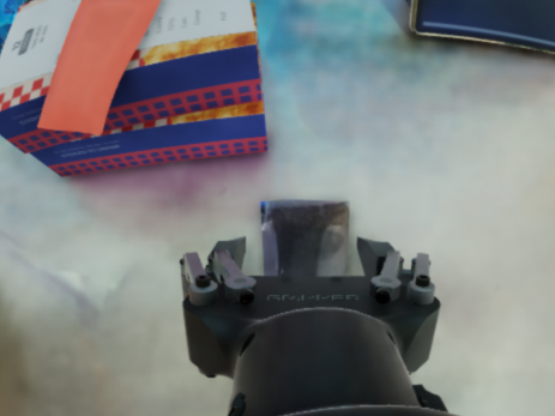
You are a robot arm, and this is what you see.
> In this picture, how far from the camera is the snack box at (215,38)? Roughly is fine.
Around 17 centimeters.
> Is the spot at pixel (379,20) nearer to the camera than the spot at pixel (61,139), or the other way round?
The spot at pixel (61,139).
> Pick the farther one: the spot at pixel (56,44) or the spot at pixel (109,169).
The spot at pixel (109,169).
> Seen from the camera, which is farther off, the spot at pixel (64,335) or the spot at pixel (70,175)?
The spot at pixel (70,175).
